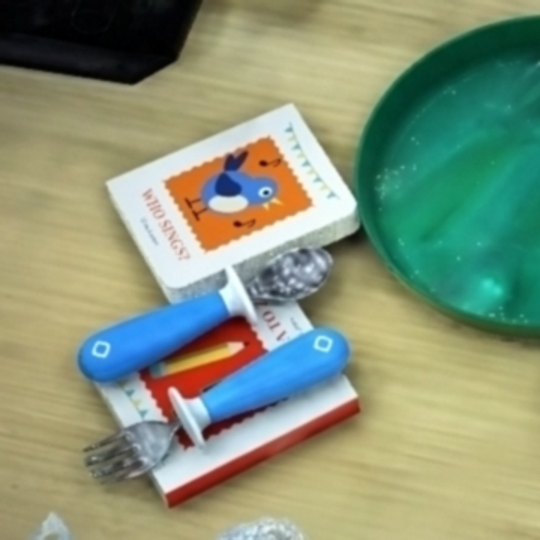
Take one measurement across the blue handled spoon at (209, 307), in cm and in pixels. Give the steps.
Actual size ≈ 12.7 cm
Edges: (78, 359), (332, 260)
Size in the image = √((332 − 78)² + (359 − 260)²) = 273 px
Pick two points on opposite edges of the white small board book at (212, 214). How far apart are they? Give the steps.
Actual size ≈ 10.0 cm
Edges: (138, 246), (331, 164)
Size in the image = √((331 − 138)² + (246 − 164)²) = 210 px
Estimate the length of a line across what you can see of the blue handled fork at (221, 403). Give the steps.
Actual size ≈ 12.9 cm
Edges: (84, 460), (349, 351)
Size in the image = √((349 − 84)² + (460 − 351)²) = 287 px
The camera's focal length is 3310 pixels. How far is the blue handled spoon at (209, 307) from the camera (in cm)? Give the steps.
Depth = focal length × actual size / size in the image = 3310 × 12.7 / 273 = 154.0 cm
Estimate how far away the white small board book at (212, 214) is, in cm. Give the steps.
Depth = focal length × actual size / size in the image = 3310 × 10.0 / 210 = 157.6 cm
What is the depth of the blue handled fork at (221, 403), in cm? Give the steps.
Depth = focal length × actual size / size in the image = 3310 × 12.9 / 287 = 148.8 cm
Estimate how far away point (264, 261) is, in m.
1.544
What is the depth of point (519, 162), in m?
1.588
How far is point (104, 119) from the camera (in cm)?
162.7
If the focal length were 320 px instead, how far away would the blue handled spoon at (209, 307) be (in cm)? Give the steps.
Depth = focal length × actual size / size in the image = 320 × 12.7 / 273 = 14.9 cm
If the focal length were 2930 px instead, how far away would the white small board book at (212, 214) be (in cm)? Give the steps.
Depth = focal length × actual size / size in the image = 2930 × 10.0 / 210 = 139.5 cm
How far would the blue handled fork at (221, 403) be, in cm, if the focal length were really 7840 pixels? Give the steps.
Depth = focal length × actual size / size in the image = 7840 × 12.9 / 287 = 352.4 cm
